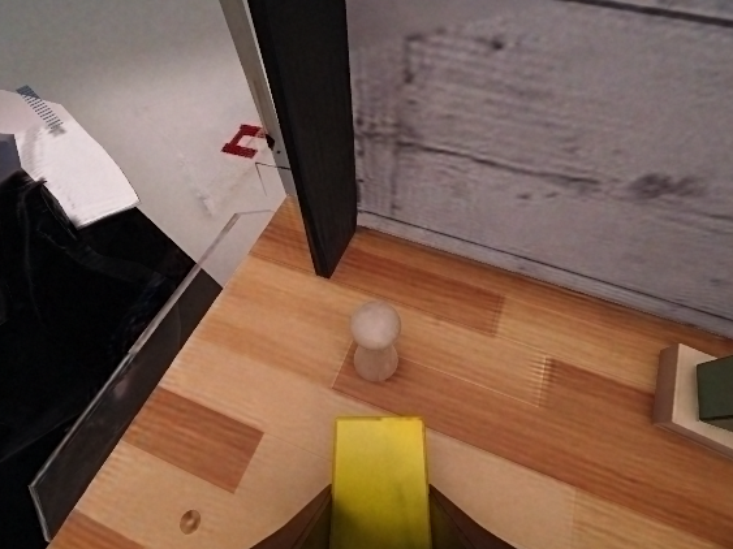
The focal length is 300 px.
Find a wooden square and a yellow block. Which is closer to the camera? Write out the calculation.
Wooden square: pixel (681, 403), depth ≈ 14.3 cm
Yellow block: pixel (395, 515), depth ≈ 8.5 cm
Compare the depths: 8.5 < 14.3
Closer to the camera: yellow block
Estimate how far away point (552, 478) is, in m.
0.14
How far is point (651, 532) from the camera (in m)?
0.13
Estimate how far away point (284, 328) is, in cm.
17.2
